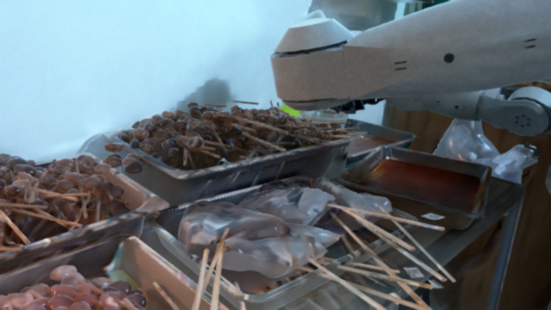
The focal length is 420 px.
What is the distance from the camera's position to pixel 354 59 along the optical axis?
48.3cm

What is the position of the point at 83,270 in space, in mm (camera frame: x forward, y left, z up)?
(551, 251, -151)

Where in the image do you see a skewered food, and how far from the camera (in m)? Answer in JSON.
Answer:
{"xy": [71, 275], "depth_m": 0.508}

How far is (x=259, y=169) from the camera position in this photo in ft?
2.593

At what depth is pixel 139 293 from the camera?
507mm

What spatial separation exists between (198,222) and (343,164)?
0.493 metres

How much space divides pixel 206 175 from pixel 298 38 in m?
0.299

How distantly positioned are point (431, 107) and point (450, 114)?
58mm

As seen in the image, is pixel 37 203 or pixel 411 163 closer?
pixel 37 203

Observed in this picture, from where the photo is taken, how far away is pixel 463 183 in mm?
974

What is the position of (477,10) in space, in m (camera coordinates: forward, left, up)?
(0.460, -0.220, 0.157)

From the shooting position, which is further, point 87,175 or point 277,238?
point 87,175

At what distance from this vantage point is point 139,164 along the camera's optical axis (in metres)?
0.696

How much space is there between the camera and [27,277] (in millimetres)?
508

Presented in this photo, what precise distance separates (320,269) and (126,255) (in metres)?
0.268

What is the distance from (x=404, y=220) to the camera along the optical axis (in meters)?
0.580

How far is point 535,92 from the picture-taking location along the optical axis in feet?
3.470

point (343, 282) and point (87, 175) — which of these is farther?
point (87, 175)
